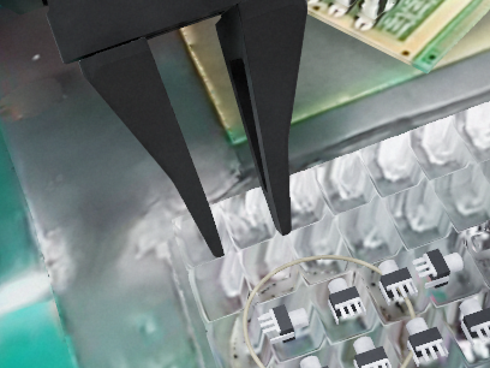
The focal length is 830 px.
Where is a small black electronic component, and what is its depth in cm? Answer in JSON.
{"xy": [287, 322], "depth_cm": 28.3}
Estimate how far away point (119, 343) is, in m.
0.306
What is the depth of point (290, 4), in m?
0.232
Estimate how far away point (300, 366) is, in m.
0.280
